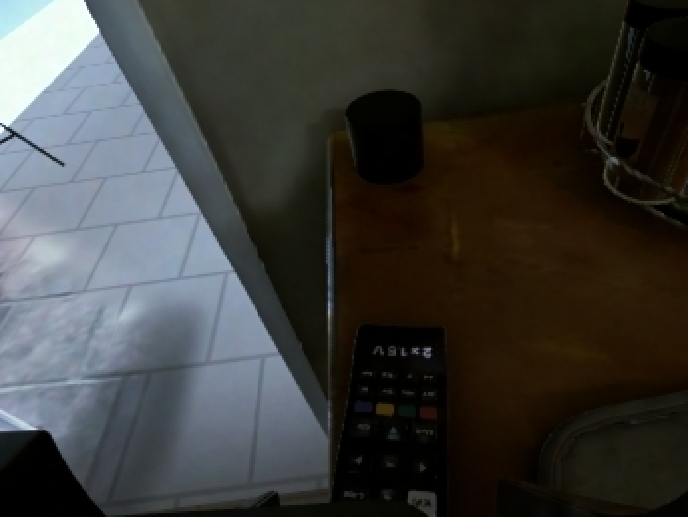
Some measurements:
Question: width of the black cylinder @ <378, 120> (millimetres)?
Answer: 53 mm

